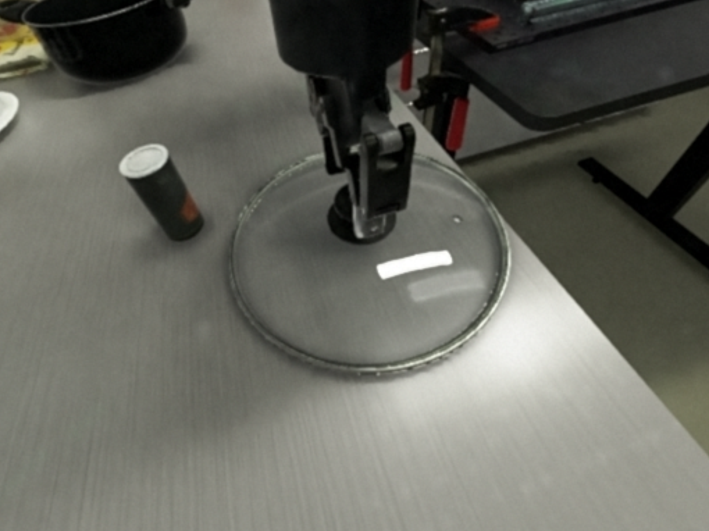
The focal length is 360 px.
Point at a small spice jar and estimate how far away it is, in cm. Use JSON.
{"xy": [178, 221], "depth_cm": 33.1}
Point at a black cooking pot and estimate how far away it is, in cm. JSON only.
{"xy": [146, 13], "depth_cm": 55.3}
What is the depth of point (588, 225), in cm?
139.5
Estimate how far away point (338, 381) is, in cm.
24.9
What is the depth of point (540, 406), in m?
0.226
